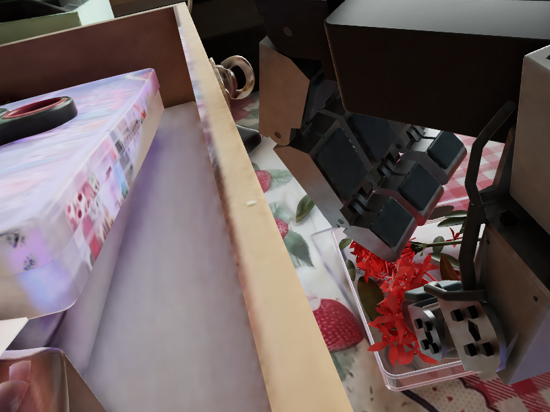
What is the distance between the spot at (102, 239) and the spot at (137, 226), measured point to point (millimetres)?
73
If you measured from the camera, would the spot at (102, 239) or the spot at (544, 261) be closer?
spot at (544, 261)
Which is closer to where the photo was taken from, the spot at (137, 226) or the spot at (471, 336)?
spot at (471, 336)
